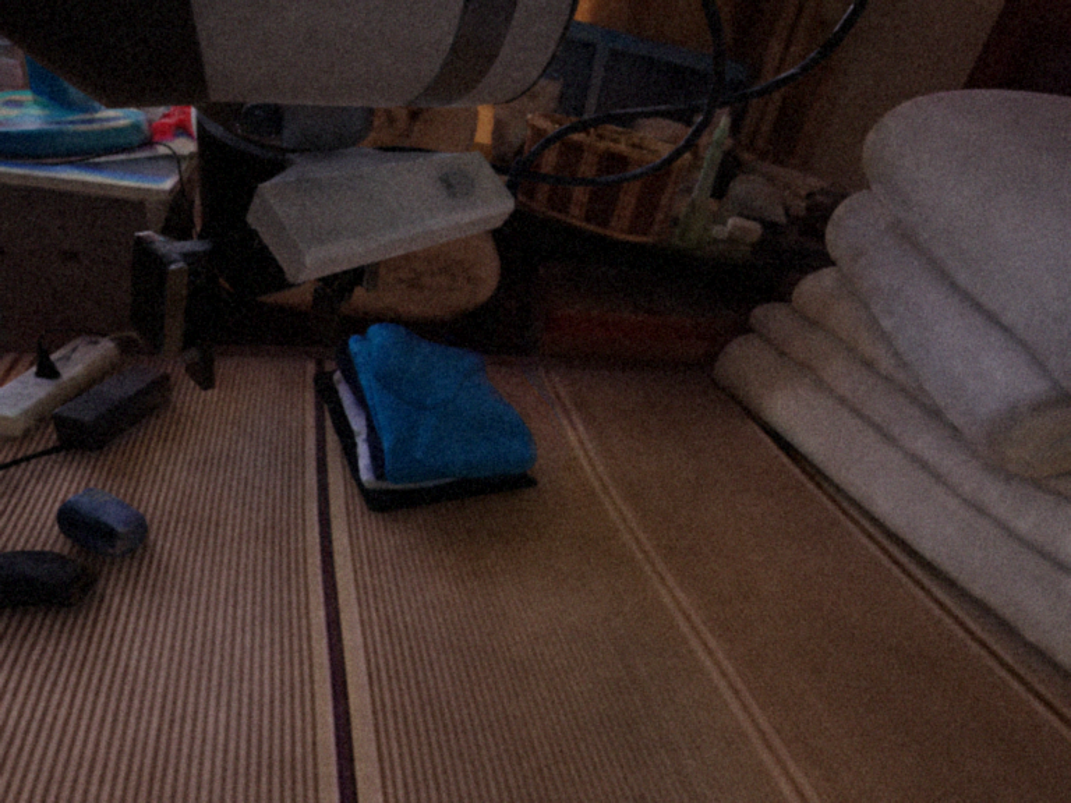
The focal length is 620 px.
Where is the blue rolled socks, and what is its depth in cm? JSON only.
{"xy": [81, 524], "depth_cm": 60.9}
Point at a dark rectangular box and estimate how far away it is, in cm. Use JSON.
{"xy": [120, 411], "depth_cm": 76.9}
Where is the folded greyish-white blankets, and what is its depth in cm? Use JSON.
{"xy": [989, 488], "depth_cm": 86.6}
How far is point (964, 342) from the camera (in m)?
0.893
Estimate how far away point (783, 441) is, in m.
1.107
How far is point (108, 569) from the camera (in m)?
0.616
